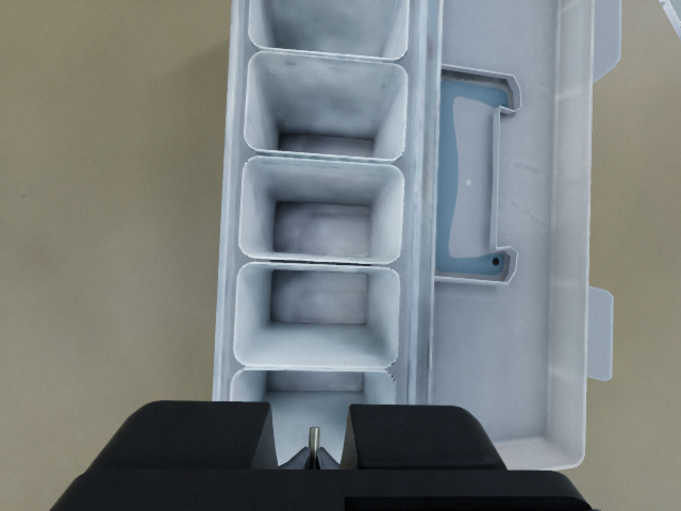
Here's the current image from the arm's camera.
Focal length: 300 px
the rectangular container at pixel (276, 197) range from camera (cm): 24.3
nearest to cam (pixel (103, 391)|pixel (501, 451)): pixel (501, 451)
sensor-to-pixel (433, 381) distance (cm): 18.5
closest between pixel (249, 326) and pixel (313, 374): pixel (249, 326)
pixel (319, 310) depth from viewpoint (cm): 25.6
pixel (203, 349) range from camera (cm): 25.4
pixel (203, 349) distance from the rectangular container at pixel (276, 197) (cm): 14.2
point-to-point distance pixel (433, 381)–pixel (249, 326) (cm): 11.9
